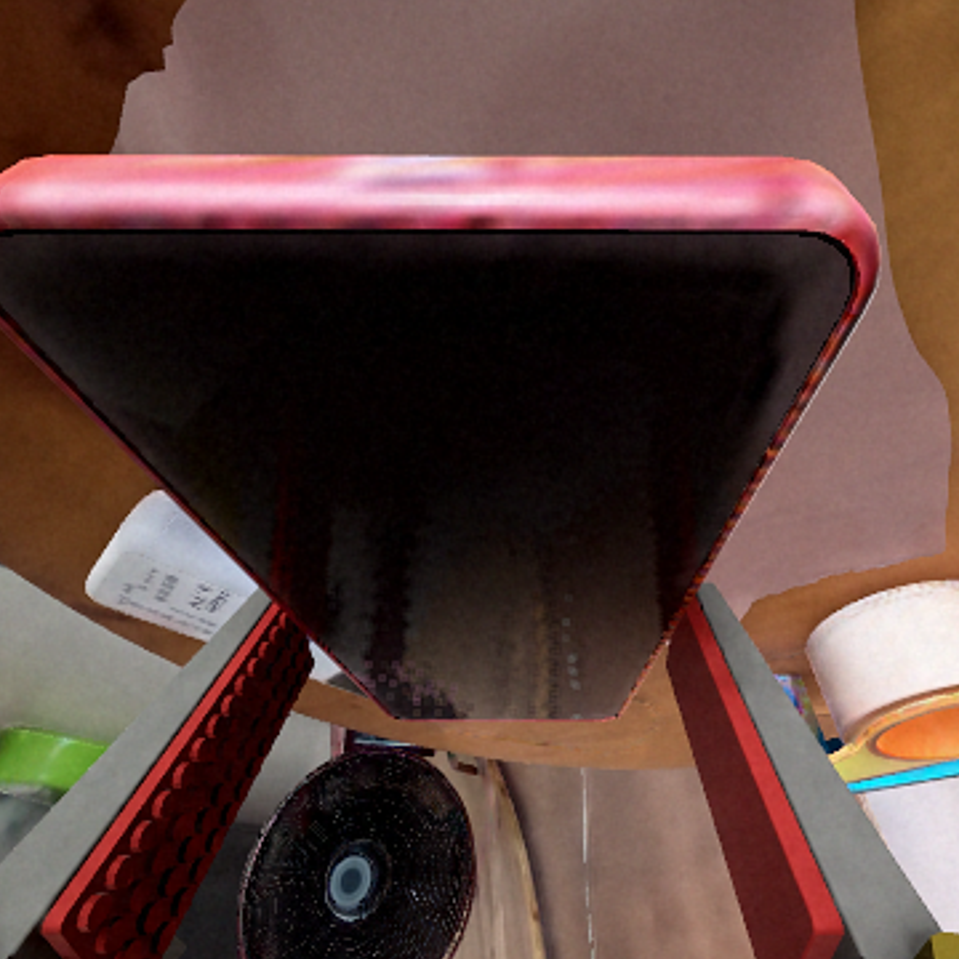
What is the distance that the fingertips are from the tape dispenser? Tell me briefly.
Answer:
Approximately 204 mm.
